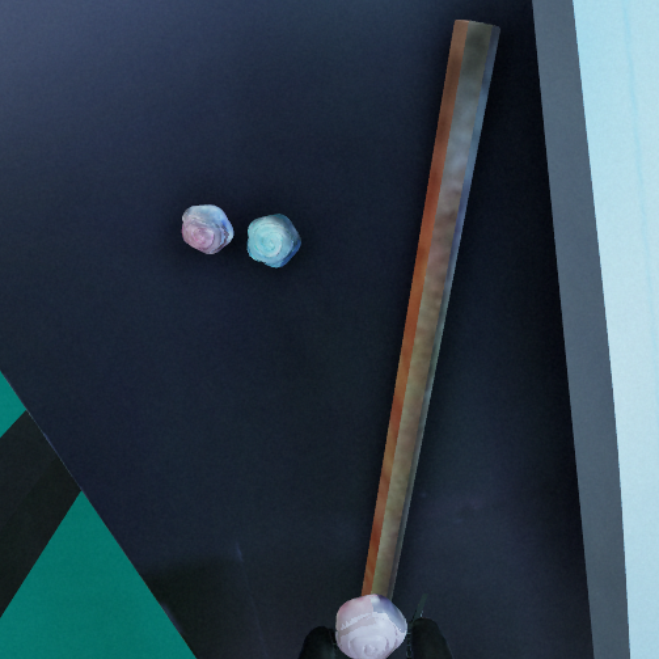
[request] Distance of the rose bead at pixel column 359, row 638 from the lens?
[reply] around 8.5cm
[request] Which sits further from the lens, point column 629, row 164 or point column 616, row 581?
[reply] point column 616, row 581
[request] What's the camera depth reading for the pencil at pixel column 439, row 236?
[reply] around 11.5cm
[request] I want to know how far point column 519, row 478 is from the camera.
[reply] around 14.7cm
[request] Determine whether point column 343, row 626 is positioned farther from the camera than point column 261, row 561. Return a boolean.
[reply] false
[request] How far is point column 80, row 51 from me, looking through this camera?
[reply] around 11.1cm
